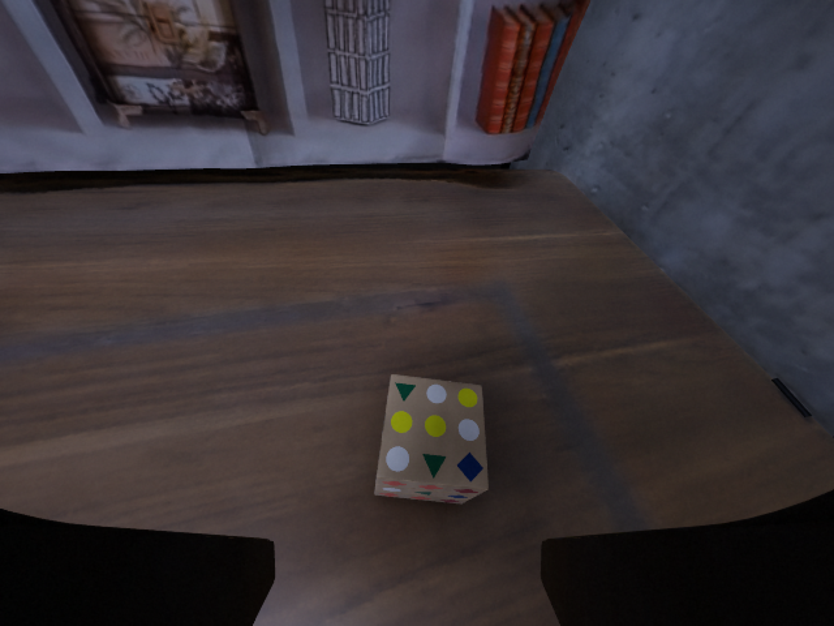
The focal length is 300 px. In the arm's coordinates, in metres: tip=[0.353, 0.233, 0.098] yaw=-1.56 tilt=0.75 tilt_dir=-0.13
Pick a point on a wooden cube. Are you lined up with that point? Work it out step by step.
Wooden cube: at (433, 451)
Going straight down, the gripper lands at: (386, 556)
Offset right in the image ~ 0.018 m
Offset up in the image ~ 0.043 m
Image right, in the arm's axes = (cos(yaw), sin(yaw)) = (cos(-1.56), sin(-1.56)) = (0.011, -1.000)
Image up, in the arm's axes = (-sin(yaw), cos(yaw)) = (1.000, 0.011)
Move = offset right * image right + offset up * image up = 0.018 * (0.011, -1.000) + 0.043 * (1.000, 0.011) = (0.043, -0.018) m
Goal = tip + move = (0.353, 0.233) + (0.043, -0.018) = (0.396, 0.215) m
Length of the move = sqrt(0.043**2 + (-0.018)**2) = 0.047 m
Lined up (within 0.02 m)? 0.047 >= 0.02, so no
